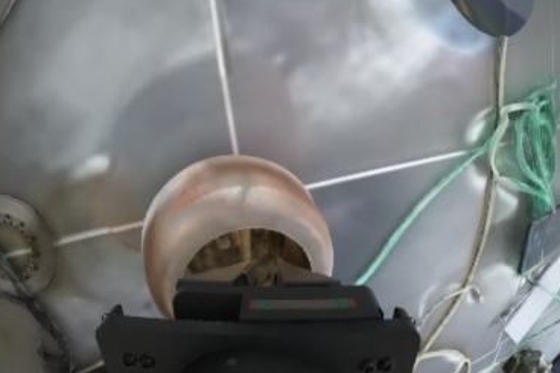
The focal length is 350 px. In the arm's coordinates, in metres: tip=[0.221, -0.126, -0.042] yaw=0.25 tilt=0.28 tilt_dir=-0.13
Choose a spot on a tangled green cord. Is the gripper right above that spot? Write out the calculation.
Tangled green cord: pixel (550, 159)
Going straight down, the gripper lands at: (254, 247)
Error right in the picture ~ 0.399 m
Error up in the picture ~ 0.031 m
Picture right, in the arm's axes = (cos(yaw), sin(yaw)) = (cos(0.25), sin(0.25)) = (0.969, 0.247)
Picture up, in the arm's axes = (-sin(yaw), cos(yaw)) = (-0.247, 0.969)
Move = error right * picture right + error up * picture up = 0.399 * (0.969, 0.247) + 0.031 * (-0.247, 0.969) = (0.379, 0.129) m
New position = tip + move = (0.221, -0.126) + (0.379, 0.129) = (0.600, 0.003) m
Length of the move = sqrt(0.379**2 + 0.129**2) = 0.400 m
Lined up (within 0.02 m)? 0.400 >= 0.02, so no
